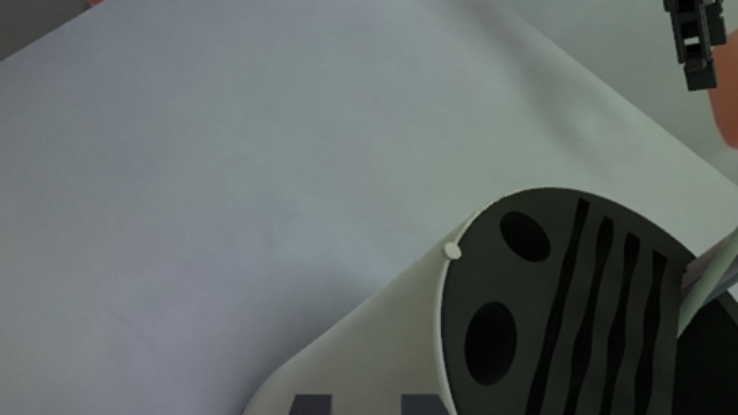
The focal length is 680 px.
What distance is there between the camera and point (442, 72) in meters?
0.588

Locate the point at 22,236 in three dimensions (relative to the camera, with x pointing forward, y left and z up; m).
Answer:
(0.358, 0.184, -0.015)

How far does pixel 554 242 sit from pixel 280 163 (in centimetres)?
25.6

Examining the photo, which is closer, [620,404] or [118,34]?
[620,404]

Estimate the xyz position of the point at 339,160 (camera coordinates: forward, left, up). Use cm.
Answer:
(48.3, 2.1, 3.3)

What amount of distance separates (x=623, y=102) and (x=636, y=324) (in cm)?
50.3

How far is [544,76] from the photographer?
0.652 m

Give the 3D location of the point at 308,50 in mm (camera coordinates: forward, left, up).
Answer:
(529, 47, 122)

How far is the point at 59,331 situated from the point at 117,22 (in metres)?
0.225

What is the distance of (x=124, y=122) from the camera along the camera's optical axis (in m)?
0.422

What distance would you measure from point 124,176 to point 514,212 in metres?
0.256

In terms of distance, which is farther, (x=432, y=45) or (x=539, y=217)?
(x=432, y=45)

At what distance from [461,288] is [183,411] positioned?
7.91 inches

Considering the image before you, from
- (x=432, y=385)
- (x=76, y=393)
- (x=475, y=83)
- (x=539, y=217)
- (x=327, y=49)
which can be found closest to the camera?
(x=432, y=385)

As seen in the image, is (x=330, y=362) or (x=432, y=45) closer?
(x=330, y=362)

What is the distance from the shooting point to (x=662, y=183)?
2.106ft

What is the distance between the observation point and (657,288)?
252mm

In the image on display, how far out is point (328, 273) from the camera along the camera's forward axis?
43.0cm

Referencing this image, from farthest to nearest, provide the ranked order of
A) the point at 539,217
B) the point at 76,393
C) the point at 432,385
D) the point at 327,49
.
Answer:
the point at 327,49 → the point at 76,393 → the point at 539,217 → the point at 432,385

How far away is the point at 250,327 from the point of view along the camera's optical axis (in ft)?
1.272

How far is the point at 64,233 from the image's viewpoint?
0.368m

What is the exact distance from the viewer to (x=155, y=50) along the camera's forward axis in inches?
18.22

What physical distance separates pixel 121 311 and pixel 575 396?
246 millimetres
